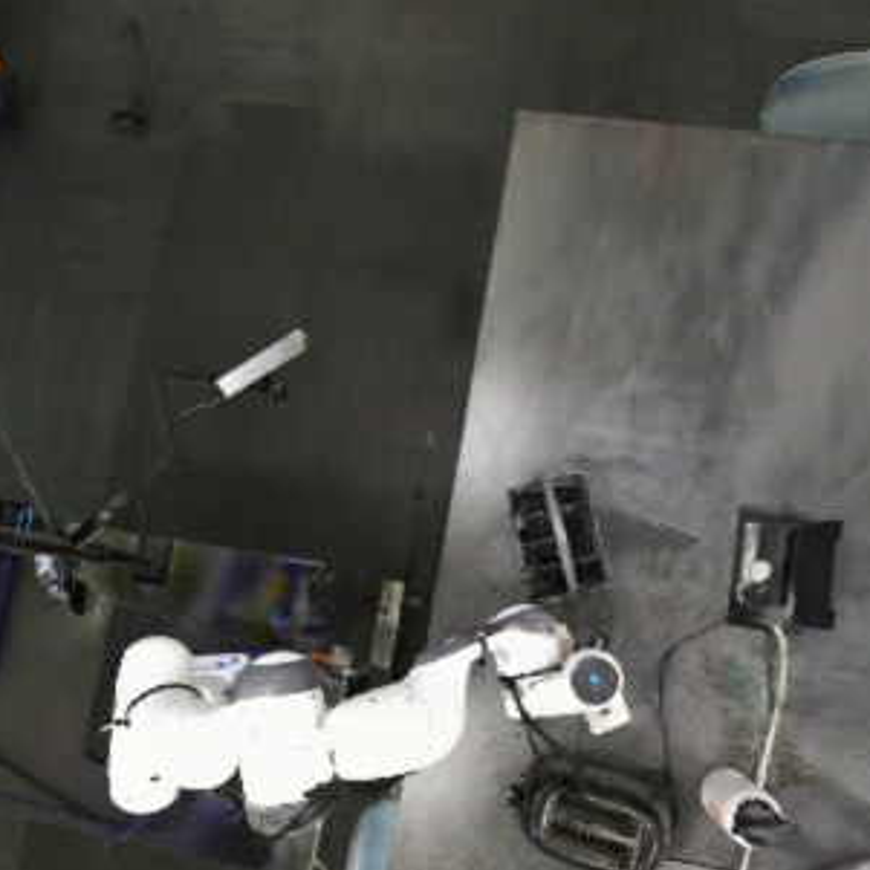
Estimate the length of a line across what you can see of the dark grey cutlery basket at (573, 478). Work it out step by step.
True size ≈ 21.8 cm
Edges: (542, 474), (573, 598)
Size in pixels = √((573 - 542)² + (598 - 474)²) = 128 px
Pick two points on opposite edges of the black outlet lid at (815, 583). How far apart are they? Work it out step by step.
True size ≈ 19.7 cm
Edges: (812, 626), (821, 520)
Size in pixels = √((821 - 812)² + (626 - 520)²) = 106 px
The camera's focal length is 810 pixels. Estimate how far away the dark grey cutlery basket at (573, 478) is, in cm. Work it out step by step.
Depth = focal length · true size / size in pixels = 810 · 21.8 / 128 = 138.0 cm
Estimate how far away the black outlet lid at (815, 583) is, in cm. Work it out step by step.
Depth = focal length · true size / size in pixels = 810 · 19.7 / 106 = 150.5 cm
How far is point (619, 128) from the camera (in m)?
1.721
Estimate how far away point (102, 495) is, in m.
2.750
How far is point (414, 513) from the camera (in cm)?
262.1
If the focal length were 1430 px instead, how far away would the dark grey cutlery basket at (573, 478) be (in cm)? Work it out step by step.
Depth = focal length · true size / size in pixels = 1430 · 21.8 / 128 = 243.5 cm
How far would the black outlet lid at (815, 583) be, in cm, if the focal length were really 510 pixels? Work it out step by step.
Depth = focal length · true size / size in pixels = 510 · 19.7 / 106 = 94.8 cm
